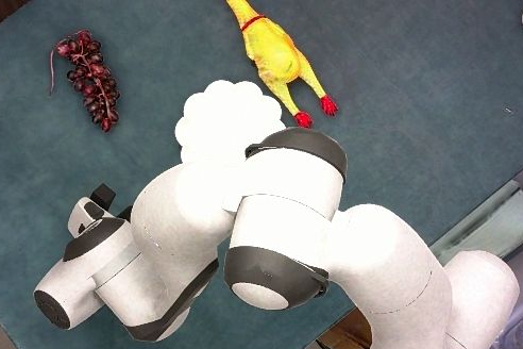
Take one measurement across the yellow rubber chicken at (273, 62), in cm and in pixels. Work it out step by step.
Physical span: about 7.0 cm
Opposite edges: (259, 74), (295, 46)
Apparent span = sqrt((295 - 259)^2 + (74 - 46)^2) = 46 px
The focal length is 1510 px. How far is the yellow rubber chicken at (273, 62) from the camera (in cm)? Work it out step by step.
Depth = focal length * physical span / apparent span = 1510 * 7.0 / 46 = 229.8 cm
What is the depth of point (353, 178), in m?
2.337
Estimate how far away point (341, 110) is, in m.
2.360
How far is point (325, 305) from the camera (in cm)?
229.8
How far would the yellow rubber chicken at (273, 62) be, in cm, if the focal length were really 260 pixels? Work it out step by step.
Depth = focal length * physical span / apparent span = 260 * 7.0 / 46 = 39.6 cm
